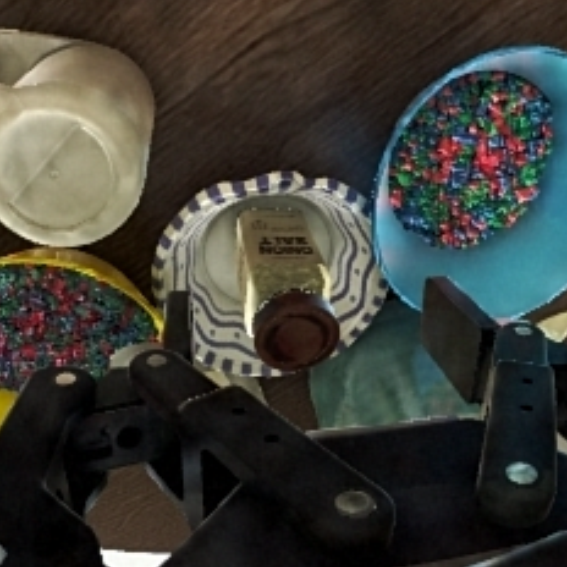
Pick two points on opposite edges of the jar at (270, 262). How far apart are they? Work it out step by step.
Actual size ≈ 4.8 cm
Edge pixels: (237, 274), (317, 248)
Apparent size = √((317 − 237)² + (274 − 248)²) = 84 px
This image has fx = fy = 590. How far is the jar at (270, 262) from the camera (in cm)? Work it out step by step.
Distance from the camera = focal length × actual size ÷ apparent size = 590 × 4.8 ÷ 84 = 33.7 cm
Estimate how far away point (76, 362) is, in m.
0.402
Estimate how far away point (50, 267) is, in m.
0.347
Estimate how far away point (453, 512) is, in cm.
7.4
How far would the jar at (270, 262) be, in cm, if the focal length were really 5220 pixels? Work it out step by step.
Distance from the camera = focal length × actual size ÷ apparent size = 5220 × 4.8 ÷ 84 = 298.3 cm
